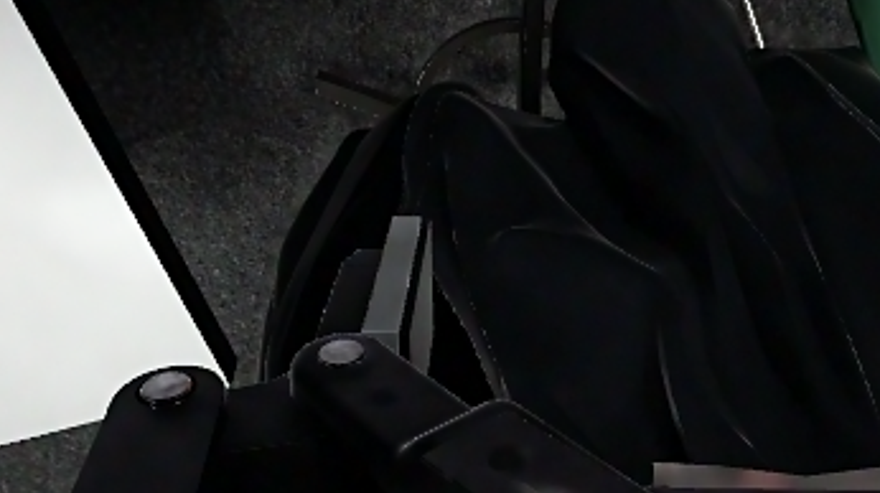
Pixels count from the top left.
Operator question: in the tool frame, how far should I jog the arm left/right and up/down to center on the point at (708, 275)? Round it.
0.08 meters to the right / 0.18 meters down.
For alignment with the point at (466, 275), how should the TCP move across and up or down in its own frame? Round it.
0.06 meters to the left / 0.21 meters down.
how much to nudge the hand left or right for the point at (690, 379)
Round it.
0.06 meters to the right.
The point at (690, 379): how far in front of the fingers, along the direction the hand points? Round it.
0.25 meters.
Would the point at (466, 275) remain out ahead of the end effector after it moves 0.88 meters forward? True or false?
False.
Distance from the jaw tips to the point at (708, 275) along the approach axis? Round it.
0.33 meters.
